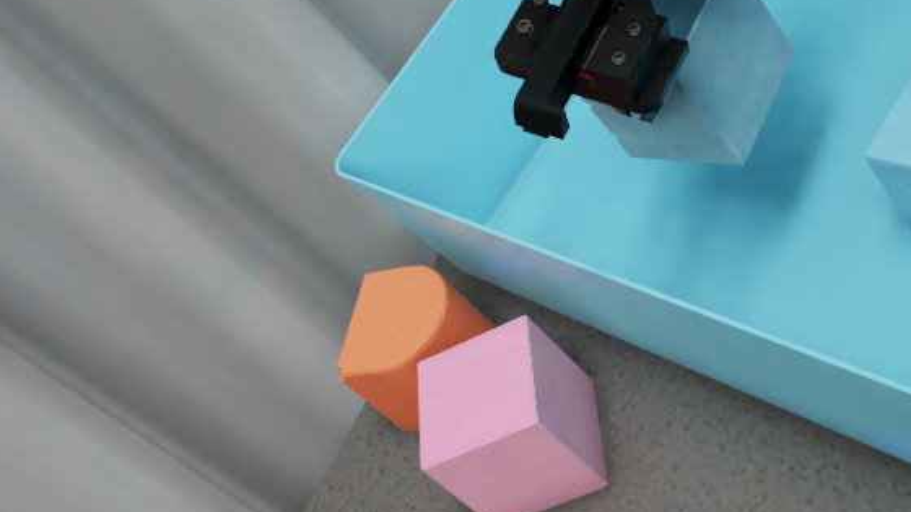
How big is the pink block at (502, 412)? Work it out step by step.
Physical span ≈ 7.8 cm
Edges: (474, 338), (540, 511)
Span in the image = √((540 − 474)² + (511 − 338)²) = 185 px
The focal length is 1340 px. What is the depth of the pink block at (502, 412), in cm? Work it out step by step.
Depth = focal length × physical span / span in the image = 1340 × 7.8 / 185 = 56.5 cm
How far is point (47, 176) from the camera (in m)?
0.57
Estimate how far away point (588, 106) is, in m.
0.70
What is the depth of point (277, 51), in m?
0.65
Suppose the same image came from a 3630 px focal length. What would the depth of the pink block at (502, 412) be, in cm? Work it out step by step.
Depth = focal length × physical span / span in the image = 3630 × 7.8 / 185 = 153.0 cm
